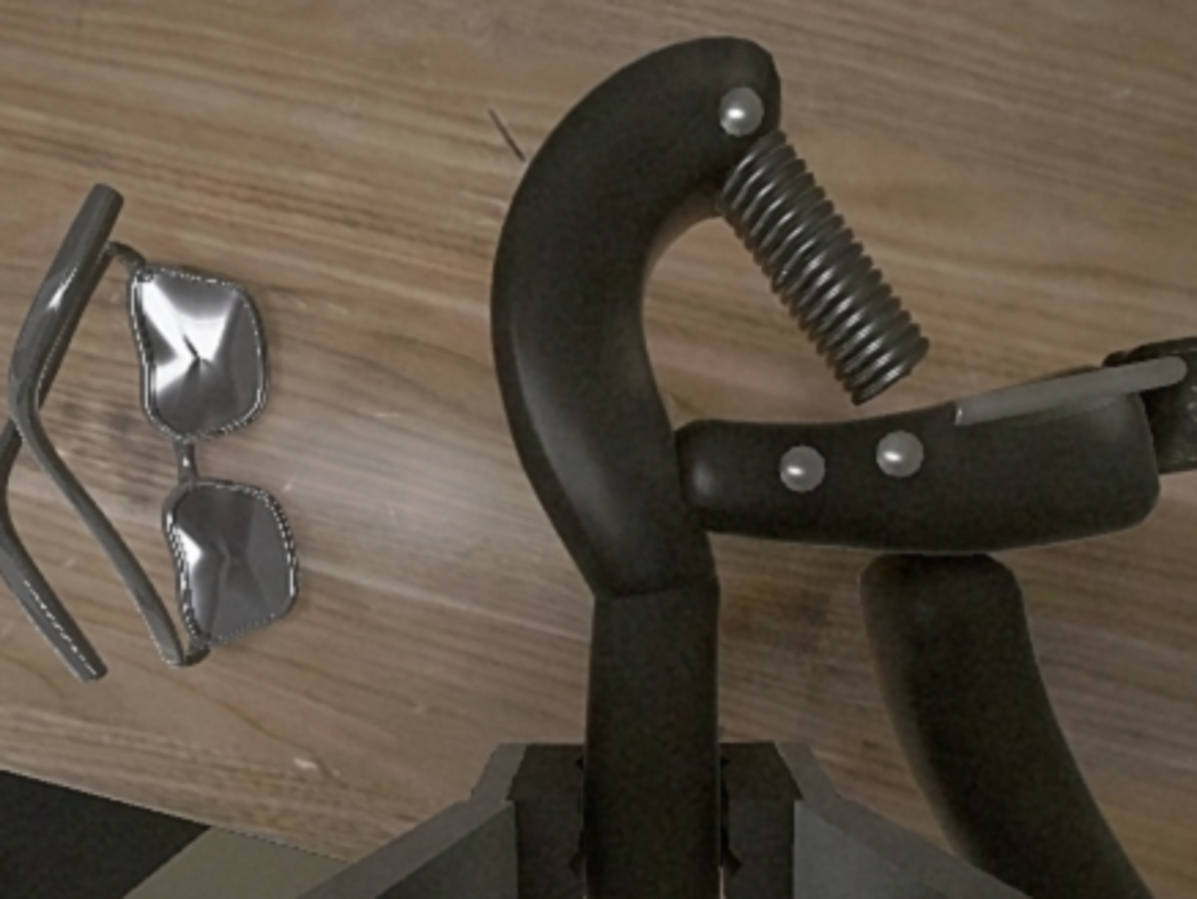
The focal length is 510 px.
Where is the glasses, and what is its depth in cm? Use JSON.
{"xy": [209, 357], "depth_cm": 18.6}
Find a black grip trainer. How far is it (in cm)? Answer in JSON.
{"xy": [590, 390], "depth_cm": 6.4}
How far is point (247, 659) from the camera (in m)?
0.196
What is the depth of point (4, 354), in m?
0.192
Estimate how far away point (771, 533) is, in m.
0.066
